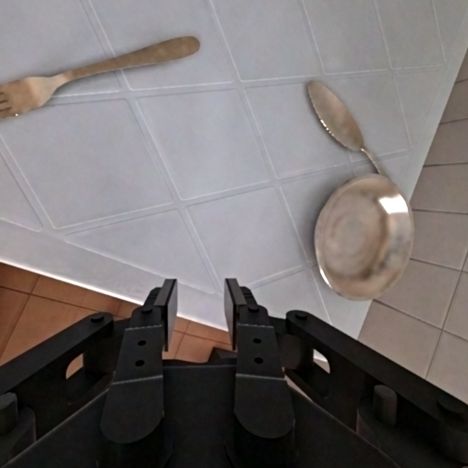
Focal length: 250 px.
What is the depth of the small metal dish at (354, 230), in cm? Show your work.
Real size ~ 15.1 cm
Opposite edges: (364, 173), (364, 301)
Size in pixels = 301 - 173 = 128 px
Depth = focal length * real size / size in pixels = 250 * 15.1 / 128 = 29.5 cm
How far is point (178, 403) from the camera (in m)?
0.06
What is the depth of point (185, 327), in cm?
107.6
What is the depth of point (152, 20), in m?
0.23
